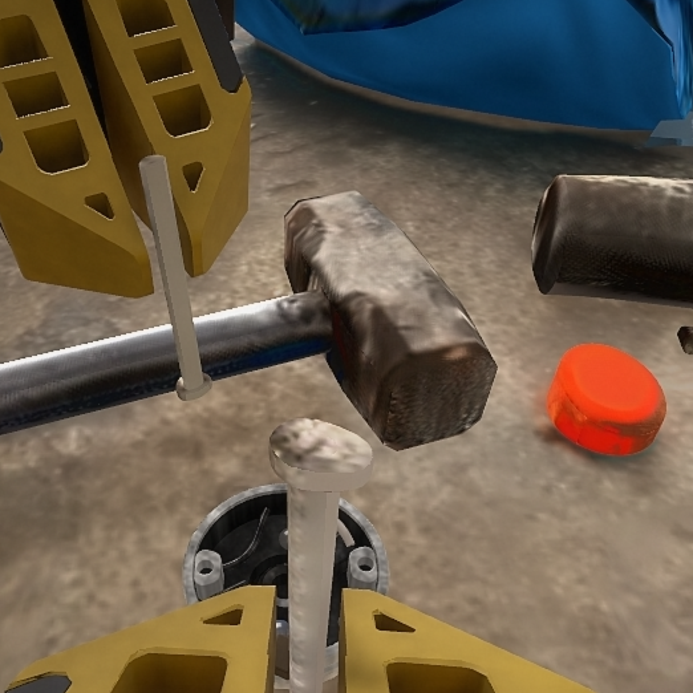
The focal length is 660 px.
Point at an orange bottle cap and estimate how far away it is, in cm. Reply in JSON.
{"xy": [631, 402], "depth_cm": 23.0}
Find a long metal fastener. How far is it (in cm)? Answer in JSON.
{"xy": [316, 487], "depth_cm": 6.8}
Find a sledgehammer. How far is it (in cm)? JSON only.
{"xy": [344, 284], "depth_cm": 23.6}
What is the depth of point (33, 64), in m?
0.133
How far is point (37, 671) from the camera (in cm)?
6.8
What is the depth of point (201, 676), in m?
0.074
